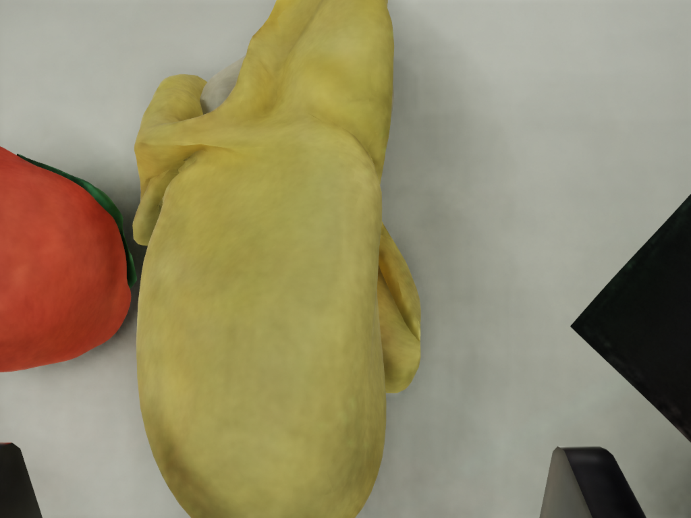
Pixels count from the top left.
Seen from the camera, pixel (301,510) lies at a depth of 4.0 inches.
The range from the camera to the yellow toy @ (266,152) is 4.5 inches.
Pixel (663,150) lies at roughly 7.1 inches from the camera.
